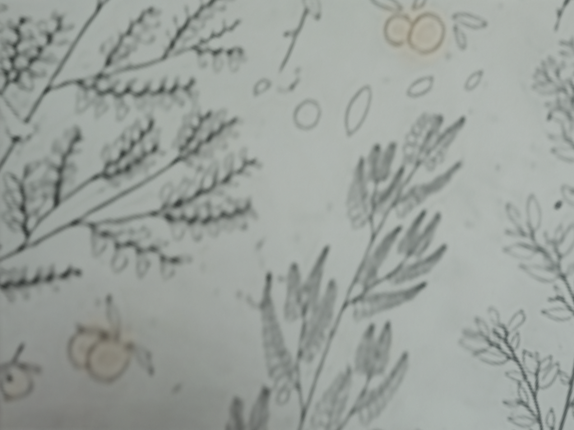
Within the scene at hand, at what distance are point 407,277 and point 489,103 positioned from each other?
43mm

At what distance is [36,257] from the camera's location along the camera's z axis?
0.147 meters

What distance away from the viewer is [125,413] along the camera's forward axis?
0.147m

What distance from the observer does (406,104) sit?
0.150m

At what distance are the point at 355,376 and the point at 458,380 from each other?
2.3cm

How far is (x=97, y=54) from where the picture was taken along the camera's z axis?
14.8 cm

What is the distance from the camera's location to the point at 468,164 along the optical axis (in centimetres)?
15.1

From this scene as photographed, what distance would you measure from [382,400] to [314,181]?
0.051 m

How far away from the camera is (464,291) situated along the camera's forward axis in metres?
0.150

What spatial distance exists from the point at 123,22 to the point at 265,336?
0.076 metres

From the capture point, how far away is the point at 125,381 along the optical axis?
147 mm

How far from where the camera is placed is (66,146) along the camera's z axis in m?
0.147

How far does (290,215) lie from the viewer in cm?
14.9

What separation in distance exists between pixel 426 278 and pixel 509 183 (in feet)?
0.093

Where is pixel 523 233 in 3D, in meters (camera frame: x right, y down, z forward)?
(0.053, 0.004, 0.151)

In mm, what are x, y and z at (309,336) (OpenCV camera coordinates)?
(5, 27, 149)

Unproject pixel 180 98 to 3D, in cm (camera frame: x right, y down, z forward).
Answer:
(-2.4, -2.6, 14.8)

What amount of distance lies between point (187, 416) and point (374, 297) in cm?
4.9
